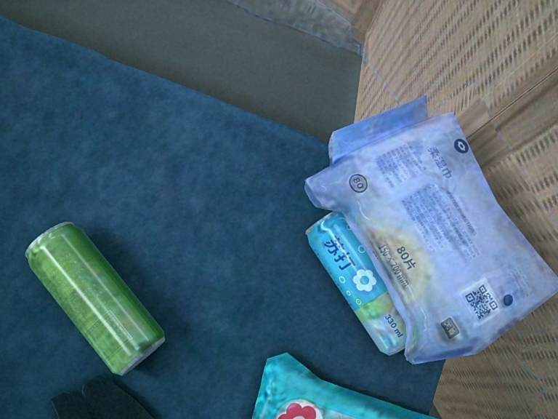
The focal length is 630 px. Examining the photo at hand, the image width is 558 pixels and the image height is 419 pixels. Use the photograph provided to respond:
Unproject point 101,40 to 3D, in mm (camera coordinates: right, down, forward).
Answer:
(-420, -400, 1481)

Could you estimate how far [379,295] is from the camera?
0.592m

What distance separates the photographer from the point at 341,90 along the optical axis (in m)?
1.529

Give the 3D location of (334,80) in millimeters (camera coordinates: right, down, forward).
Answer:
(136, -316, 1533)

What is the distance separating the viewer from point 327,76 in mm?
1533

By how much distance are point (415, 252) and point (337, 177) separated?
0.324ft

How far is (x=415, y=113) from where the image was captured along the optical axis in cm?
63.6

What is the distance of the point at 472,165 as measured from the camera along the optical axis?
63.9cm

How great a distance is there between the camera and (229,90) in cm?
149.2

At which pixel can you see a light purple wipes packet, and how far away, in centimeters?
[485, 276], 58.2 centimeters

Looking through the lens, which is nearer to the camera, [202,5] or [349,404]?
[349,404]

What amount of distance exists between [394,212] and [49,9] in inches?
47.61

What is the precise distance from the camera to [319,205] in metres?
0.588

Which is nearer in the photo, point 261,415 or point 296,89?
point 261,415

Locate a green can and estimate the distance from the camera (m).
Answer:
(65, 249), 0.564 m

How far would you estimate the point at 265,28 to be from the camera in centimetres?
154.2

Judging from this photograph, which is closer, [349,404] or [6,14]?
[349,404]

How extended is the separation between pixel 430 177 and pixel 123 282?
308 mm

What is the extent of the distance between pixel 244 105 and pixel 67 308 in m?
0.989
